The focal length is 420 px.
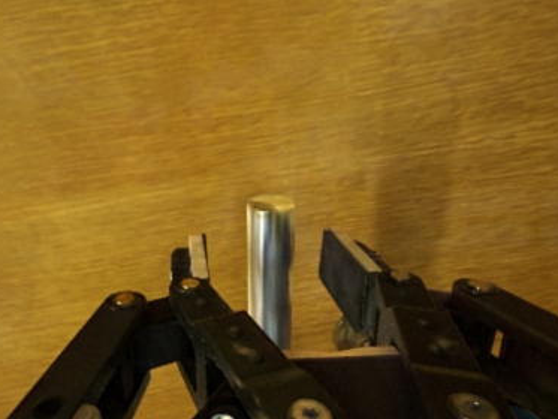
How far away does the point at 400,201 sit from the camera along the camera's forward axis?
0.801 ft

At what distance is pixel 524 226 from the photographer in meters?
0.280

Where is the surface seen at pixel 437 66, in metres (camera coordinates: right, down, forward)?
(0.070, -0.068, 0.219)

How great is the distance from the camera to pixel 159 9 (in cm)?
16.4

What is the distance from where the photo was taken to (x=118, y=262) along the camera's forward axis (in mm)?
201

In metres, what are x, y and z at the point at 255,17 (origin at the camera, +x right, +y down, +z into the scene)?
(-0.012, -0.082, 0.180)

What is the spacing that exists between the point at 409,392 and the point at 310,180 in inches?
5.62

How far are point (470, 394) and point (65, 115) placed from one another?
167mm

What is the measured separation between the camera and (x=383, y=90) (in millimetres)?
215

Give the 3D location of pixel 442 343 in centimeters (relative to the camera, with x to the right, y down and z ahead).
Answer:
(3.0, 2.7, 9.4)

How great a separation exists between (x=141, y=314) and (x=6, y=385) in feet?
0.556

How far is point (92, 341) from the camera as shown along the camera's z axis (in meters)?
0.089

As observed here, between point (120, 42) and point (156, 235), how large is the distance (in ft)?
0.301

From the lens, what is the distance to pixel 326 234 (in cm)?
16.7

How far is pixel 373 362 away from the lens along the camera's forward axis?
9.3 cm

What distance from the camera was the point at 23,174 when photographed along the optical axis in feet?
0.551

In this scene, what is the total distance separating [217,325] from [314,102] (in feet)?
0.455
